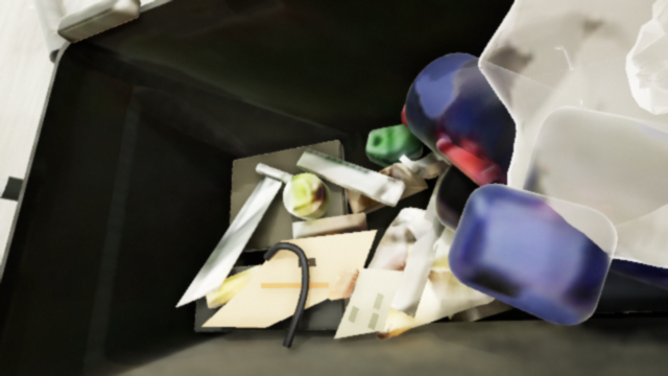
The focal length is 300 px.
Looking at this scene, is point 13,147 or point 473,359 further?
point 13,147

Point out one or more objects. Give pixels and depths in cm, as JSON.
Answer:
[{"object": "long white block", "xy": [339, 170], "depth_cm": 20.6}, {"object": "silvery white strip", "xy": [228, 258], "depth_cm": 19.4}]

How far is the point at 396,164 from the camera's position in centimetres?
20.2

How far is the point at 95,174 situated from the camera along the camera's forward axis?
15.6cm

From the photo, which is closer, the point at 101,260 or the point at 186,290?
the point at 101,260

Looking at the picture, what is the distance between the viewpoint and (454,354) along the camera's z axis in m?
0.129

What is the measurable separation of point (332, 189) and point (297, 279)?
0.072 meters

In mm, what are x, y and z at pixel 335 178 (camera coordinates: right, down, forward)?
(1, -7, 205)

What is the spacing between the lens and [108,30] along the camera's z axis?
0.148 meters

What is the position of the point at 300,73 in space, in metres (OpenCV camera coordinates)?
(-0.020, -0.067, 0.177)

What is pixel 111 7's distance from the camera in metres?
0.136

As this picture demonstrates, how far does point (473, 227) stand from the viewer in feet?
0.313

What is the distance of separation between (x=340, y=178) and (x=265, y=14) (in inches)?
4.08

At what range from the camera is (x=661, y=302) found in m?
0.128

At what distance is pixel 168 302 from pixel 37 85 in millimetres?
442

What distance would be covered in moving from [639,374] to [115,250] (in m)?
0.223

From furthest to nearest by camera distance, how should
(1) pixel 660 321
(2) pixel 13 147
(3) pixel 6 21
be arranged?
(3) pixel 6 21, (2) pixel 13 147, (1) pixel 660 321

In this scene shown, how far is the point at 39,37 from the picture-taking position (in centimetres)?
45.3
